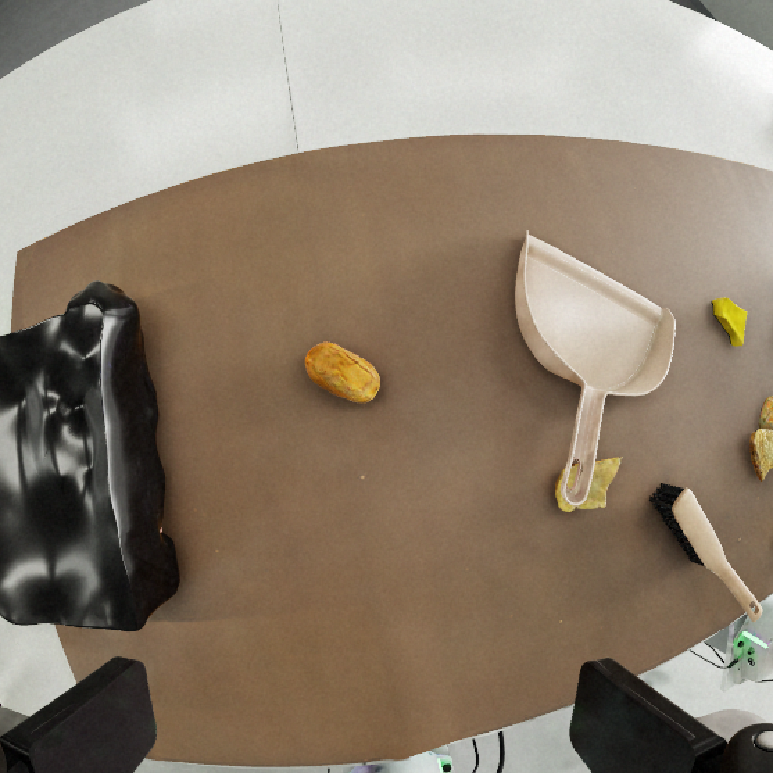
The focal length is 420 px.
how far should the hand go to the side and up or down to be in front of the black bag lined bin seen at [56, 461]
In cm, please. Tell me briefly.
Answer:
33.3 centimeters left and 4.0 centimeters up, roughly.
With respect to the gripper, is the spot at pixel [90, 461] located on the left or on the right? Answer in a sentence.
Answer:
That's left.
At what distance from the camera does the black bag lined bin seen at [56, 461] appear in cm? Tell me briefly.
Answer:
36.1 centimeters from the camera.
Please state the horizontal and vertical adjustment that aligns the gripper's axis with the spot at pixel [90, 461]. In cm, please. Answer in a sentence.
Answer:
The gripper should go 28.7 centimeters left and 4.3 centimeters up.
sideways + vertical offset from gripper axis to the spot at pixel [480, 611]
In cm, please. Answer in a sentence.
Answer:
To line the gripper up with the spot at pixel [480, 611] in its own frame, it should move 13.3 centimeters right and 12.7 centimeters down.
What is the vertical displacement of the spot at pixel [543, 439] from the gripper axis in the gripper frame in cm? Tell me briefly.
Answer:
Target offset 7.5 centimeters up.
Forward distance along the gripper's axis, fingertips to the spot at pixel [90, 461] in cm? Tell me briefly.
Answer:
About 29.0 centimeters.
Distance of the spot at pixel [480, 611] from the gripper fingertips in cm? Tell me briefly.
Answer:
42.6 centimeters.
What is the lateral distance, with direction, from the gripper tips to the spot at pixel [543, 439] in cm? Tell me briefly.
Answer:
Maybe 20.2 centimeters right.
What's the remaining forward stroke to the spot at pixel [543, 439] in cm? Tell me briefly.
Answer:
Approx. 36.9 centimeters.
